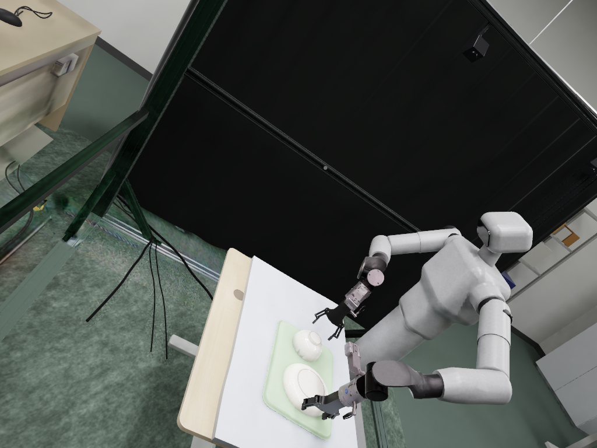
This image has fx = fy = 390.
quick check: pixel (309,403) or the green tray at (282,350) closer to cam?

pixel (309,403)

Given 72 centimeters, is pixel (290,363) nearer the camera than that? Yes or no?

no

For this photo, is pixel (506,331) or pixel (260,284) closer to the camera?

pixel (506,331)

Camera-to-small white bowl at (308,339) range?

around 137 centimeters

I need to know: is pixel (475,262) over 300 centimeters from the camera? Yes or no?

no

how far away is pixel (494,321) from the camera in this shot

around 119 centimeters

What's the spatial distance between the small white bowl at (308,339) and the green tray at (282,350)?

around 10 centimeters

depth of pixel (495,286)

around 133 centimeters

